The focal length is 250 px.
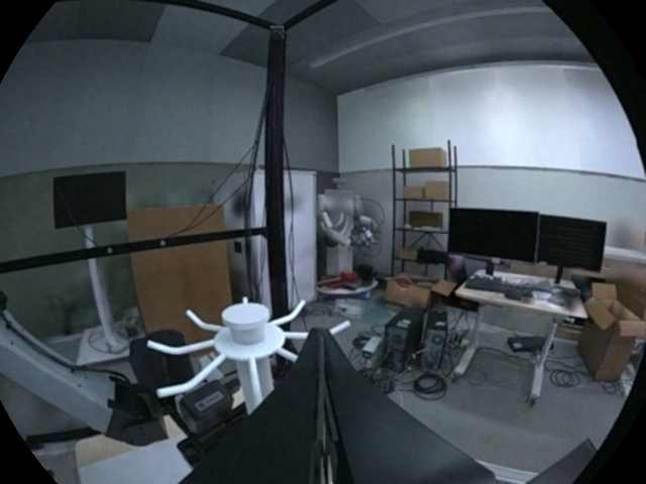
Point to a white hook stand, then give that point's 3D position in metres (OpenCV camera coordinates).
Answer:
(245, 324), at (-0.036, 0.039, 0.109)

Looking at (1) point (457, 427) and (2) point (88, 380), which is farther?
(1) point (457, 427)

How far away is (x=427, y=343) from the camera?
145.3 centimetres

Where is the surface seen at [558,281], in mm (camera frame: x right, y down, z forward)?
(1575, 267, 1107)

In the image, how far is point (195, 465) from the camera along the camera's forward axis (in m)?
0.14

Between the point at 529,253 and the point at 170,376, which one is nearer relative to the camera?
the point at 170,376

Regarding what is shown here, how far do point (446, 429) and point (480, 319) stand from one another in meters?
0.86

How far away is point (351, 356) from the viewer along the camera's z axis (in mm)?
1717

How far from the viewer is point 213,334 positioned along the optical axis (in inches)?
67.08

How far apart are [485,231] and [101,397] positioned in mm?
1765

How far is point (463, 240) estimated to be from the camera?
147.3cm

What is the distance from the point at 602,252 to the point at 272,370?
221.1cm

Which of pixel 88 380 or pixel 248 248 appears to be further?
pixel 248 248

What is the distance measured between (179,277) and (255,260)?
0.65m

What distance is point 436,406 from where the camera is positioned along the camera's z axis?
1106mm

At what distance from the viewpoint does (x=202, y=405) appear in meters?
0.14

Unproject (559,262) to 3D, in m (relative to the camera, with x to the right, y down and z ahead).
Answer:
(1.436, 0.126, 1.012)

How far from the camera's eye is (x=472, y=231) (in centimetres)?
141.6
